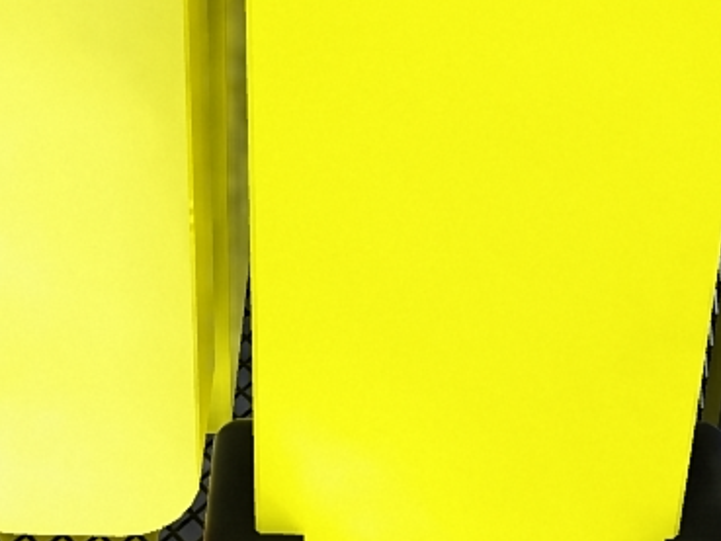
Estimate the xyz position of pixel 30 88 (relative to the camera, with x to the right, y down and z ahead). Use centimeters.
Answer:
(-2.9, -1.6, 14.8)

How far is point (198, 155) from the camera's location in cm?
15.8

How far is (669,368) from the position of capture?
104 mm

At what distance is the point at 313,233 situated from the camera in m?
0.100

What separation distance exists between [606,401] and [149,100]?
0.195ft

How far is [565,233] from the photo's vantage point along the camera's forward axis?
0.326 ft

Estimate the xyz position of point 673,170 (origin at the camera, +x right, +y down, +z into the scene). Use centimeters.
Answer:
(1.8, -0.6, 9.7)

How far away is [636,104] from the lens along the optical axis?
0.095m

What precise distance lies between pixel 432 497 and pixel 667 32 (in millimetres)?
35

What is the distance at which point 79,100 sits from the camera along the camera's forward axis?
148mm

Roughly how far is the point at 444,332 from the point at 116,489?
3.01 inches

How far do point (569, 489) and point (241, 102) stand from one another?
0.320ft

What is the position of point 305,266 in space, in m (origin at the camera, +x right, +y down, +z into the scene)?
(-0.003, 0.000, 0.101)

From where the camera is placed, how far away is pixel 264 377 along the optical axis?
0.105 m

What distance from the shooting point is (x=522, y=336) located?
10.3 centimetres

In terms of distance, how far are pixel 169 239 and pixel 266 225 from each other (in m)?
0.057

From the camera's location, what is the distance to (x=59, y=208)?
154 millimetres
